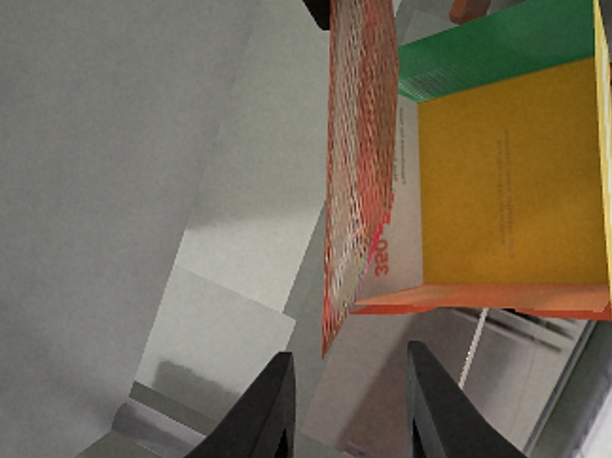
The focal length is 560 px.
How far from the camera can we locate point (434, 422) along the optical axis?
0.076 m

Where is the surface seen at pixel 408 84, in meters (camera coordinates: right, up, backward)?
(0.045, 0.063, -0.241)

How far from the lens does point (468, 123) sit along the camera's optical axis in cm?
23.8

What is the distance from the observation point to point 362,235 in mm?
110

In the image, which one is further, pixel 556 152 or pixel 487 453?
pixel 556 152

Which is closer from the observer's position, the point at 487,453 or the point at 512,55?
the point at 487,453

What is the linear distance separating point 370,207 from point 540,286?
12.8 centimetres

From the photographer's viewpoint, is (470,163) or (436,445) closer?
(436,445)

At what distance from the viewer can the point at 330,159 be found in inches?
4.94

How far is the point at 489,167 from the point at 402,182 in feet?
0.129

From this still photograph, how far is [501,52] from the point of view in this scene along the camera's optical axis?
20.5cm

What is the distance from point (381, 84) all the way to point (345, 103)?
15mm

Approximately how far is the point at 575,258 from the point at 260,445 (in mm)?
162

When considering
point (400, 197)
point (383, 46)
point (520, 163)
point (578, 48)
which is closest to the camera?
point (383, 46)

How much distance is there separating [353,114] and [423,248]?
0.152 m

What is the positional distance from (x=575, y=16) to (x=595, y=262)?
0.282 ft

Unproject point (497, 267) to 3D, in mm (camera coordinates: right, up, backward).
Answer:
(79, -16, -225)

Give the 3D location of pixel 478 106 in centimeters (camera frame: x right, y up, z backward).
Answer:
(7.4, 5.2, -23.4)

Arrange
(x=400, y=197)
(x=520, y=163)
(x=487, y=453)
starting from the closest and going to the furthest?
(x=487, y=453) → (x=520, y=163) → (x=400, y=197)

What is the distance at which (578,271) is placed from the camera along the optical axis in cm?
20.0

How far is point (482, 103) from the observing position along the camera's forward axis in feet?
0.765

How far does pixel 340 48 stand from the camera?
4.77 inches

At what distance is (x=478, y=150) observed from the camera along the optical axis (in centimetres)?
23.4
